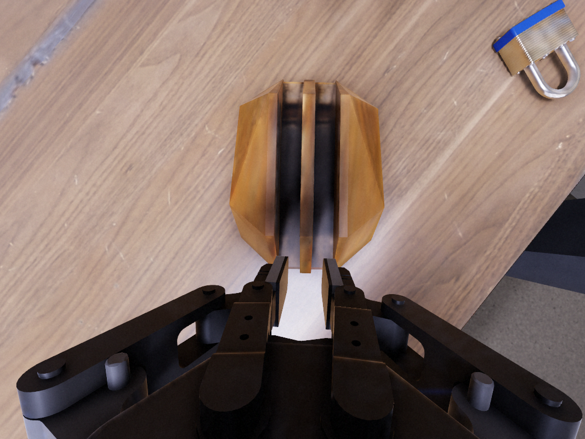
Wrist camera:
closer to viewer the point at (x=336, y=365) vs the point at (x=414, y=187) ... The point at (x=336, y=365)
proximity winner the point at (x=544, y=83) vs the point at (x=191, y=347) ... The point at (x=191, y=347)
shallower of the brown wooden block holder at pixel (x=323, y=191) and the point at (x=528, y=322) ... The brown wooden block holder at pixel (x=323, y=191)
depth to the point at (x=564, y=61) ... 22.7 cm
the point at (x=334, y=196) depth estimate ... 23.6 cm
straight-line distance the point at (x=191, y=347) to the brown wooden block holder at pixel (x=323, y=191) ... 16.7 cm
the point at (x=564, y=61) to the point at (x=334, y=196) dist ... 24.2 cm
